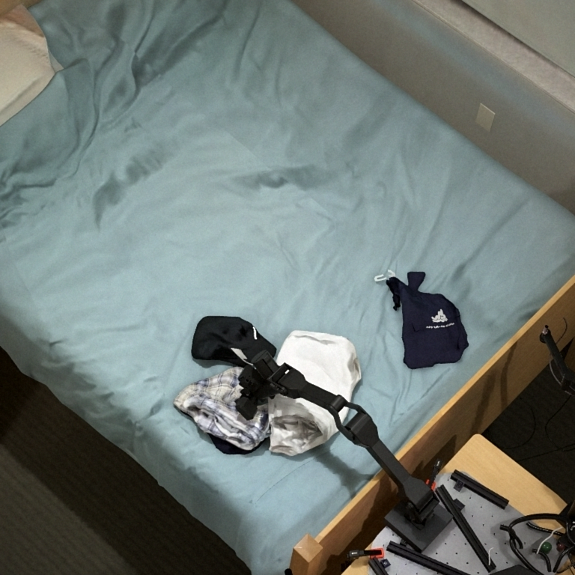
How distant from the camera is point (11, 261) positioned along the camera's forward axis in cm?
475.6

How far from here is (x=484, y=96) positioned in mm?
5546

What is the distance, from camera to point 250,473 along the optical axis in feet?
14.539

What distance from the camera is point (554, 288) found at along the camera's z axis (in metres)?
4.751

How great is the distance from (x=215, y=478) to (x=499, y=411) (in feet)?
3.535

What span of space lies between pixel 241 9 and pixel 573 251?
1432 mm

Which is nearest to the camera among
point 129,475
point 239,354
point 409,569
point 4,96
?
point 409,569

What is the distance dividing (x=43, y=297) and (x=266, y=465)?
0.885 meters

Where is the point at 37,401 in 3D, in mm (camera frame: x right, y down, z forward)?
(-891, 406, 5402)

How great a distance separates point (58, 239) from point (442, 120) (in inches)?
53.59

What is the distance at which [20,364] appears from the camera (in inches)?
192.24

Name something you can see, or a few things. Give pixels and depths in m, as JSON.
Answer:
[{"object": "black cap", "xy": [211, 341], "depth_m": 4.568}, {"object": "dark navy cloth", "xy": [424, 317], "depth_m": 4.632}]

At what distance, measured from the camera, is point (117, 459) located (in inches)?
209.04

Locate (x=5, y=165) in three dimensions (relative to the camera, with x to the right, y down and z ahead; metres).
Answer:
(-0.898, -0.387, 4.837)

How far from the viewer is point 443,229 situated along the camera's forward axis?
4.866 metres

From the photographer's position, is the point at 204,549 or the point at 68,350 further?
the point at 204,549

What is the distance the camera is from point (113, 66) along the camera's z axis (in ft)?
16.563

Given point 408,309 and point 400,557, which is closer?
point 400,557
